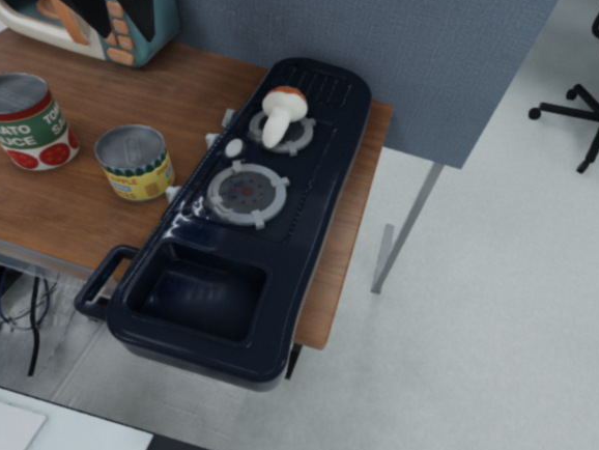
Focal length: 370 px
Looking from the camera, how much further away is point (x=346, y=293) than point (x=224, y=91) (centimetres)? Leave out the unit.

55.8

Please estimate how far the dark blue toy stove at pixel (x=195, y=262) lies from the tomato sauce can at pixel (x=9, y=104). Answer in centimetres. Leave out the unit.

24.9

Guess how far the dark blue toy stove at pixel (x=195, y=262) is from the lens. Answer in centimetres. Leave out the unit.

39.9

